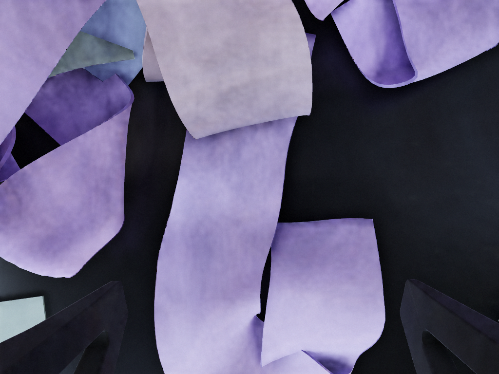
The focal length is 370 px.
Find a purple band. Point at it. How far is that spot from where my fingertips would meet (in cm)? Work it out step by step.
Where the fingertips would meet: at (262, 295), depth: about 11.4 cm
Purple band: at (224, 220), depth: about 13.9 cm
Ahead = object depth - fingertip depth = 13.9 - 11.4 = 2.5 cm
Right of the fingertips: about -1.4 cm
Down from the fingertips: about -2.1 cm
Straight-line distance = sqrt(ahead^2 + right^2 + down^2) = sqrt(2.5^2 + (-1.4)^2 + (-2.1)^2) = 3.6 cm
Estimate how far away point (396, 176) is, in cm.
16.1
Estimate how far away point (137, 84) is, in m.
0.164
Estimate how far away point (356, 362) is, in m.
0.159
